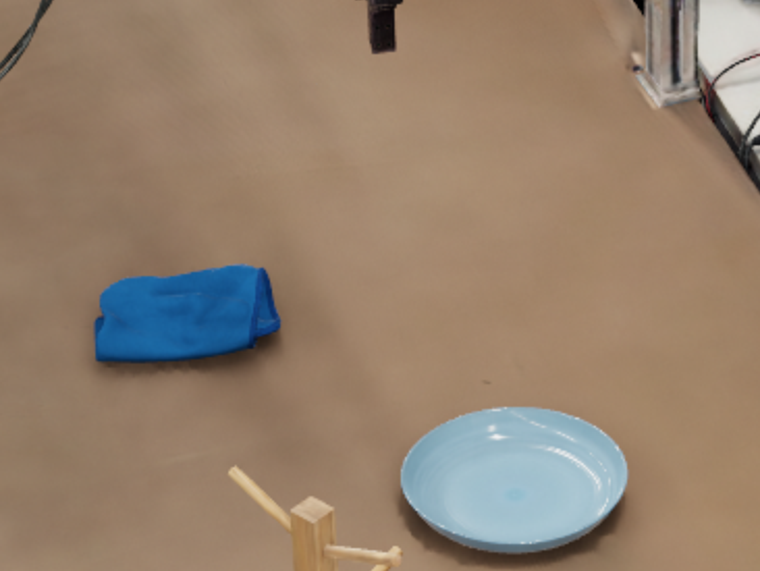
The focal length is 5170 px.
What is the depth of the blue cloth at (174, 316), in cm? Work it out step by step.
True size ≈ 16.5 cm
Edges: (93, 326), (273, 304)
Size in the image = √((273 - 93)² + (326 - 304)²) = 181 px
Distance from the camera = focal length × true size / size in the image = 5170 × 16.5 / 181 = 471.3 cm
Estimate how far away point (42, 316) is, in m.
4.72
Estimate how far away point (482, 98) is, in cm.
502.5
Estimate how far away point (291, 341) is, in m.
4.69
